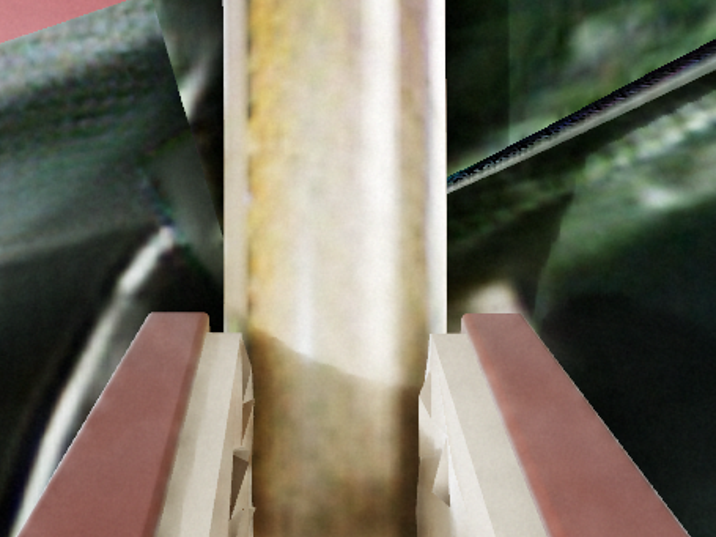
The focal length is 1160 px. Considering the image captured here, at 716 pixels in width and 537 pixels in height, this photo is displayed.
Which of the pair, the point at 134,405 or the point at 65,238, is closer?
the point at 134,405

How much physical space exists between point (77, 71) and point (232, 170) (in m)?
0.045

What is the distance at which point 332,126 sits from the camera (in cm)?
6.7

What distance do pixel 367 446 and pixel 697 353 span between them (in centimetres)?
2.8

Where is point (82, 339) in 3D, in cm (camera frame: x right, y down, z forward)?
(-2.0, 0.5, 8.4)

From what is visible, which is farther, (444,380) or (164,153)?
(164,153)

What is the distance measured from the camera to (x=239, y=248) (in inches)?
2.73

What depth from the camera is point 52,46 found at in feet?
0.362

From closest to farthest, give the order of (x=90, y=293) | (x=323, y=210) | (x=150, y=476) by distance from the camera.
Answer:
1. (x=150, y=476)
2. (x=323, y=210)
3. (x=90, y=293)

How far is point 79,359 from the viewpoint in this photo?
83mm

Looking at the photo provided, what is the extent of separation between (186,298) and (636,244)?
0.109 ft

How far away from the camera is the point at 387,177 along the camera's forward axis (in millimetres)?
67

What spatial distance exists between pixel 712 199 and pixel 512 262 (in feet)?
0.050

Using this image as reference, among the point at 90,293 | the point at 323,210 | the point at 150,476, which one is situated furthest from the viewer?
the point at 90,293

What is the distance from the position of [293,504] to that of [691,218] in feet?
0.126

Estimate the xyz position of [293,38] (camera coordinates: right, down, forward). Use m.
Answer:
(-0.004, -0.013, 0.067)

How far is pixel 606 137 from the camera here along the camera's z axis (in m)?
0.096

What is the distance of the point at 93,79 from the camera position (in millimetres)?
109

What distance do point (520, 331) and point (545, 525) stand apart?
0.021 m

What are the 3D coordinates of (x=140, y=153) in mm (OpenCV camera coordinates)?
(-19, -10, 103)

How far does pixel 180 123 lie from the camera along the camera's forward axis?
105mm

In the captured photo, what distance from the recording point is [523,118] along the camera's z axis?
0.081m

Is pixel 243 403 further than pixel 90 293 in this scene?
No
